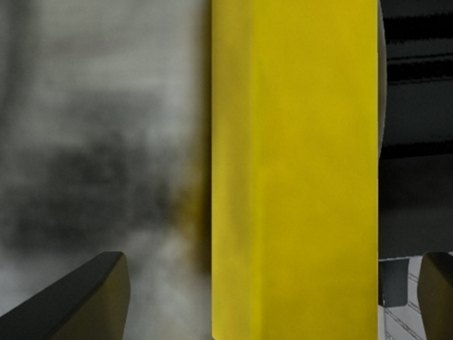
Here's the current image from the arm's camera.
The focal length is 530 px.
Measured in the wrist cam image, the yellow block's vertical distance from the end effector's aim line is 0.034 meters up.
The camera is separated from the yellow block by 0.097 meters.
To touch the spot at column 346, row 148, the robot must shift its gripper 0.014 meters right, 0.022 meters up and 0.011 meters forward.
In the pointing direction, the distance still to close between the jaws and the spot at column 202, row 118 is 0.034 meters.
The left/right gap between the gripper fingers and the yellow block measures 0.001 meters left.
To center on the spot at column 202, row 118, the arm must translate left.
